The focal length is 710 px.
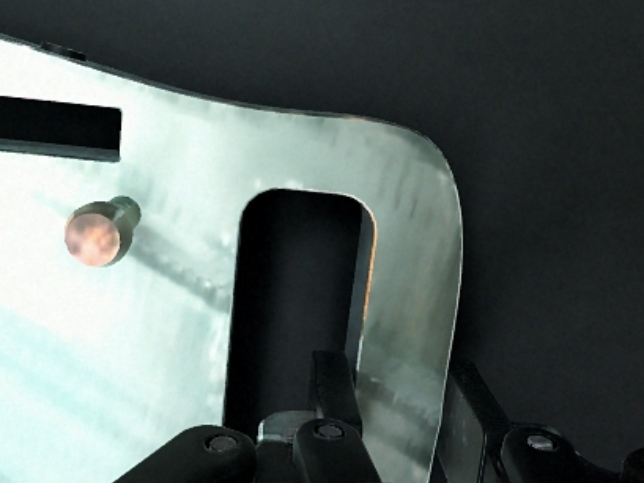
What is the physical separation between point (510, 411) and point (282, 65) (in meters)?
0.110

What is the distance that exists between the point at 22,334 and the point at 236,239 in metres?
0.050

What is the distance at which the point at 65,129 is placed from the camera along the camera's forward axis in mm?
166

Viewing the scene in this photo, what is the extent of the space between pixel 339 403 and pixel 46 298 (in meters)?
0.065

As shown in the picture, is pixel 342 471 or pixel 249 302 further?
pixel 249 302

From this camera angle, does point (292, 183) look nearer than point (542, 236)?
Yes

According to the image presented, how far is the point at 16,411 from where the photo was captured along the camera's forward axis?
0.151 meters

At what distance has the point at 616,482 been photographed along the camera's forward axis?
121 mm

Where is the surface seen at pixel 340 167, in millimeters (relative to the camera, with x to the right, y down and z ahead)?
(4, -15, 145)

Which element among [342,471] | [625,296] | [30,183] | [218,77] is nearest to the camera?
[342,471]

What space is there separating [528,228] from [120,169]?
10.2 centimetres

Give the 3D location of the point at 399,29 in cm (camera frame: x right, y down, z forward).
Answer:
(1.8, -5.0, 16.9)

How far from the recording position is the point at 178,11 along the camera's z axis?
16.3cm

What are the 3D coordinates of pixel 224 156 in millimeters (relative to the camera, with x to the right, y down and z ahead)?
(-20, -17, 143)

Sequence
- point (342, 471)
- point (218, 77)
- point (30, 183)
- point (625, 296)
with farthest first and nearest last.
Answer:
point (625, 296) > point (218, 77) > point (30, 183) > point (342, 471)

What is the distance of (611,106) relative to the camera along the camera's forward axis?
0.585 ft

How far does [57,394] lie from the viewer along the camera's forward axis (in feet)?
0.495

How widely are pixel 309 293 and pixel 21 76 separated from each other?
84mm

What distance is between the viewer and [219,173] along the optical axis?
14.4 cm

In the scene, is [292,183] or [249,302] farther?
[249,302]

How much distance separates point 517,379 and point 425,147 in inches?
3.13

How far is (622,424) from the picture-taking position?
0.199 metres

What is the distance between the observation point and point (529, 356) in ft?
0.627
